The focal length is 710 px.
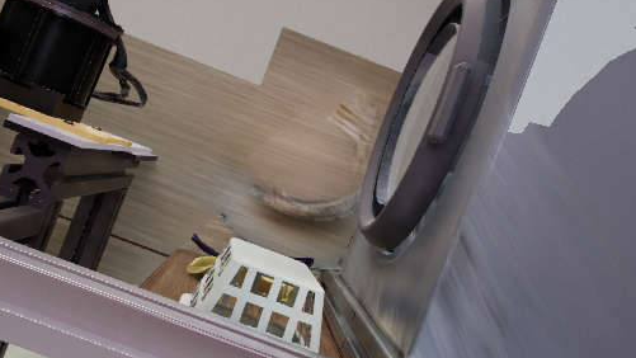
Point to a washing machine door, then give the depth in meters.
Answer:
[444,98], 0.505 meters

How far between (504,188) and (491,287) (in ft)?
0.201

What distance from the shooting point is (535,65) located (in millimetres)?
441

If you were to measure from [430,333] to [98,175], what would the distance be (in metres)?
0.375

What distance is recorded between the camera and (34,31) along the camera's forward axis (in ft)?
1.772

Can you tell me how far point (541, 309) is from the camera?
0.446 meters

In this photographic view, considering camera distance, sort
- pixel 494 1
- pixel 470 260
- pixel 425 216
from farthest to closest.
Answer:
pixel 425 216, pixel 494 1, pixel 470 260

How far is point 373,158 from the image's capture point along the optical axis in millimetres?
725

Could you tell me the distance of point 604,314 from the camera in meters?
0.449

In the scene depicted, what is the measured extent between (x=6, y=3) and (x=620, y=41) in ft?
1.490

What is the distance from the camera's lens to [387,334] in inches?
20.00

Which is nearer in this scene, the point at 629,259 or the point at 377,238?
the point at 629,259

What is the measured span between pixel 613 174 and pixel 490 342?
12.9 cm

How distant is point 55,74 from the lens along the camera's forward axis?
0.553 metres

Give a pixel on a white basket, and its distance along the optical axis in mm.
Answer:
(251, 255), 466 mm

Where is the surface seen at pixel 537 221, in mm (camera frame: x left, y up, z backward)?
(-135, -26, -444)

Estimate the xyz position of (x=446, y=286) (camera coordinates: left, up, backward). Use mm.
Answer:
(-78, -66, -441)

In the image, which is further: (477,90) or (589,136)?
(477,90)

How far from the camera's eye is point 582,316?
448mm
